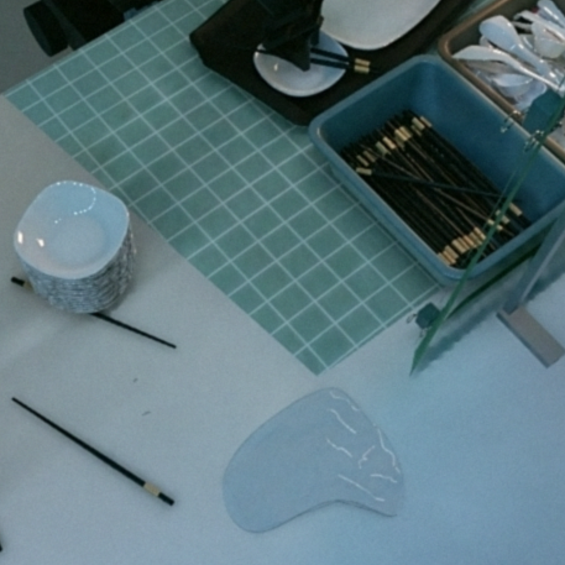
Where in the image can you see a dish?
[85, 216]

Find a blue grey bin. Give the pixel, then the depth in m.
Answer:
[336, 125], 1.109 m

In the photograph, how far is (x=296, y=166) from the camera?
3.810 feet

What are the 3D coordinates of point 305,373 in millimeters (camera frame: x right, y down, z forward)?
(29, 114, 1023)

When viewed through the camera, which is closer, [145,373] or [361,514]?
[361,514]

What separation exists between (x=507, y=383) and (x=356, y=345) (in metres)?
0.189

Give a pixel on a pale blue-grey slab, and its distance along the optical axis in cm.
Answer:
(292, 474), 95.6 cm

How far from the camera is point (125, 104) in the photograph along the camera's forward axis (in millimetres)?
1205

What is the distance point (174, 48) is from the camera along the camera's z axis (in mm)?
1255

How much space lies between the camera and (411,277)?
1085 millimetres

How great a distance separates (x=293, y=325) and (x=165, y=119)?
1.238 ft

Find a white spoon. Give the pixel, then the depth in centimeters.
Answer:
[558,31], 116.6 centimeters

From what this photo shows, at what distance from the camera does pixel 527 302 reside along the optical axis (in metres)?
1.074

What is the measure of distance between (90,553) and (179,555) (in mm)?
101

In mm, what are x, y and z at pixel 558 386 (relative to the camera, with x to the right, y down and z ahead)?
(337, 127, 1023)

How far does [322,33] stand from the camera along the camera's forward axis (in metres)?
1.230

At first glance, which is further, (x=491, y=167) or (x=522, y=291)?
(x=491, y=167)

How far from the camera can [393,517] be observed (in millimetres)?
947

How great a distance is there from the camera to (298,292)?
107.2 centimetres

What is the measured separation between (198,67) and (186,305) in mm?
400

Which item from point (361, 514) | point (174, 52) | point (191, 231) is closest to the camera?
point (361, 514)
